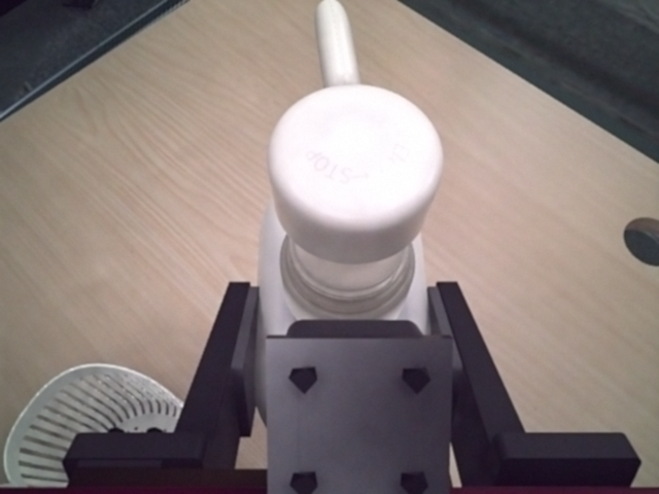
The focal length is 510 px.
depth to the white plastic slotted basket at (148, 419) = 39.6 centimeters.
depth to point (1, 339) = 42.6 centimeters.
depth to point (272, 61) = 56.2 centimeters.
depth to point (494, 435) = 10.4 centimeters.
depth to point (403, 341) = 7.4 centimeters.
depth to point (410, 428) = 7.5 centimeters.
